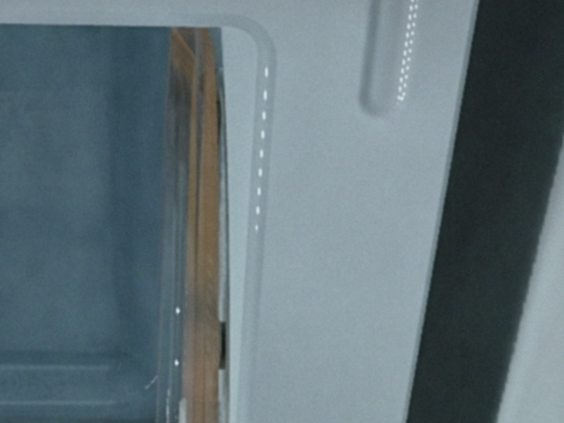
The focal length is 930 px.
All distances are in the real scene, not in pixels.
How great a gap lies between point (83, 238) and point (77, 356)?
0.069 meters

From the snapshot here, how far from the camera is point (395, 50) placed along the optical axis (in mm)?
132

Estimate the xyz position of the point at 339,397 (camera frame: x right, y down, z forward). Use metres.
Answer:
(0.010, 0.031, 0.156)

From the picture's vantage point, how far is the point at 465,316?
19.8cm

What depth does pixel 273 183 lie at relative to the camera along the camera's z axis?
0.137m

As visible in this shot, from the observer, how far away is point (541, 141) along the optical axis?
6.40 inches

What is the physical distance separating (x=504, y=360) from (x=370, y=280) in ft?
0.145

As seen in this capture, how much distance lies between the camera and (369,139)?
13.6cm

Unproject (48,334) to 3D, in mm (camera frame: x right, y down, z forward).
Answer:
(-119, 63, 465)

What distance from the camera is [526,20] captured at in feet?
0.560

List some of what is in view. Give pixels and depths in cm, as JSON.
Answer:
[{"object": "turntable plate", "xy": [194, 131], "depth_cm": 16.2}]

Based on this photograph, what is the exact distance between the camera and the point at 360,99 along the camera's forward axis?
0.133 metres

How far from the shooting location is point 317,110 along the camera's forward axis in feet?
0.436
